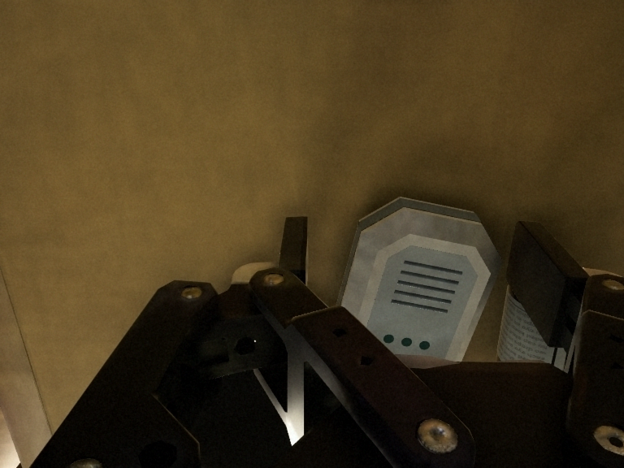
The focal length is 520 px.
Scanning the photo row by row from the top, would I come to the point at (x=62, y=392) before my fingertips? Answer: no
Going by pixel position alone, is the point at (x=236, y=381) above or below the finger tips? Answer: below
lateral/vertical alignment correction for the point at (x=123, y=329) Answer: 4.0 inches left, then 1.6 inches down
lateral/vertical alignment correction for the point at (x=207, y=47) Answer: 2.4 inches left, then 2.3 inches up
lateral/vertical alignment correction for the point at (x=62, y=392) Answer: 5.2 inches left, then 2.9 inches down
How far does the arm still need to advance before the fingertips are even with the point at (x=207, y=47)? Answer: 0.2 inches
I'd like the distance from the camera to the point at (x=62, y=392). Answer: 8.2 inches
